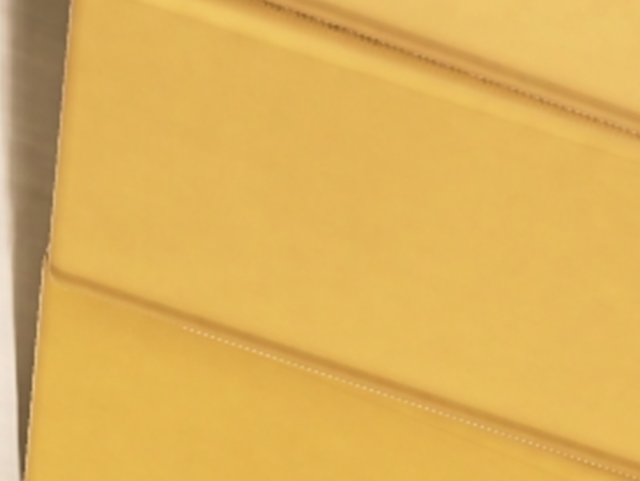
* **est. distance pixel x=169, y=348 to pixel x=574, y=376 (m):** 0.045
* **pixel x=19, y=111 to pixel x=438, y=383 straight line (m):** 0.112
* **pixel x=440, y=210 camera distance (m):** 0.382
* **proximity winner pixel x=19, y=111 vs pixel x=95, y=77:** pixel x=95, y=77
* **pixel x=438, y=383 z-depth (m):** 0.399
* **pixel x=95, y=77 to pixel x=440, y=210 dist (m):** 0.035
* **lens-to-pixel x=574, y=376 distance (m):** 0.392
